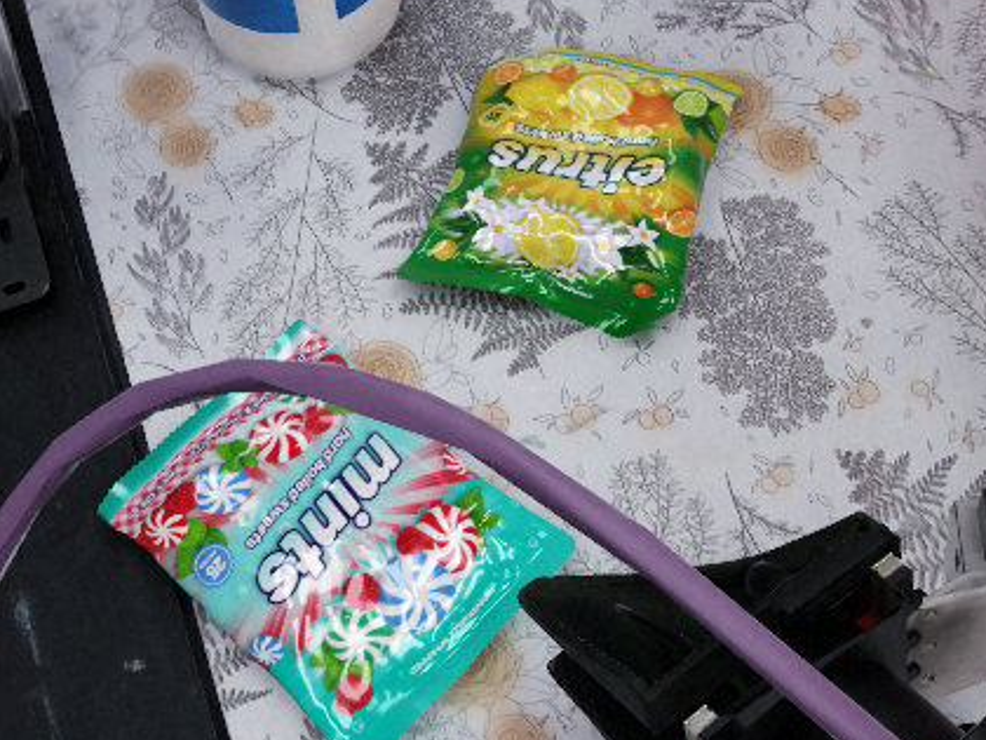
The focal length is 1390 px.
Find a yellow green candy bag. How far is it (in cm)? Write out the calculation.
Position in the image: (552, 144)
Edge pixels: (460, 145), (696, 219)
Span in the image = sqrt((696 - 460)^2 + (219 - 145)^2) = 247 px
Physical span: about 12.5 cm
Distance from the camera = focal length * physical span / span in the image = 1390 * 12.5 / 247 = 70.3 cm
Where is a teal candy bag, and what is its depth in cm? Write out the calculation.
Position in the image: (376, 616)
Edge pixels: (199, 409), (474, 662)
Span in the image = sqrt((474 - 199)^2 + (662 - 409)^2) = 374 px
Physical span: about 17.2 cm
Distance from the camera = focal length * physical span / span in the image = 1390 * 17.2 / 374 = 63.9 cm
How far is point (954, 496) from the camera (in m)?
0.625
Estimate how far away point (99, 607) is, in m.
0.623
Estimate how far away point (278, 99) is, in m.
0.736
